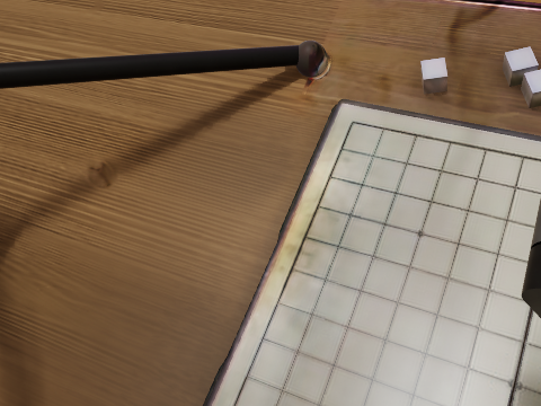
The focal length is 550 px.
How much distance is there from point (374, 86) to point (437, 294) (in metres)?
0.112

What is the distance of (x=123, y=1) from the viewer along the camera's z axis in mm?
335

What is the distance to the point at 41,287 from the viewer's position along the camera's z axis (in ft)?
0.829

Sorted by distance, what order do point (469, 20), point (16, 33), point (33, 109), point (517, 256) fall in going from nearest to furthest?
1. point (517, 256)
2. point (469, 20)
3. point (33, 109)
4. point (16, 33)

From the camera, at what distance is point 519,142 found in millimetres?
207

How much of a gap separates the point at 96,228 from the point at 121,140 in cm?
4.9

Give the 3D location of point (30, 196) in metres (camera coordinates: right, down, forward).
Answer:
(-0.119, -0.003, 0.280)

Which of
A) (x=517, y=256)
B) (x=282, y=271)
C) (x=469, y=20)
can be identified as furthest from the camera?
(x=469, y=20)

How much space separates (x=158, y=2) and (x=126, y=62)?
115mm

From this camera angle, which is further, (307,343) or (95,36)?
(95,36)

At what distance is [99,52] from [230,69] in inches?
4.25

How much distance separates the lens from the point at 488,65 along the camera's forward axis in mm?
246

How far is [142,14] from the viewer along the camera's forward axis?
325 mm

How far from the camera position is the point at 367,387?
18.0cm

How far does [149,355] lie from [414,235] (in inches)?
4.57

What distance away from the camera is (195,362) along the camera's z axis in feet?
0.711

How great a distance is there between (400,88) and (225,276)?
118 mm

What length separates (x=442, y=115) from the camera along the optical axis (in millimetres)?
240

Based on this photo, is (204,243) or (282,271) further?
(204,243)

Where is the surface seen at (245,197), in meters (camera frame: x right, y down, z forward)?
(-0.011, -0.002, 0.247)

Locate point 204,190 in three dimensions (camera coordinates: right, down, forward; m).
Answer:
(-0.030, -0.006, 0.254)

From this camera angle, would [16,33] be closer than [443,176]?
No

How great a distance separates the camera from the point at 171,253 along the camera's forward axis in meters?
0.243
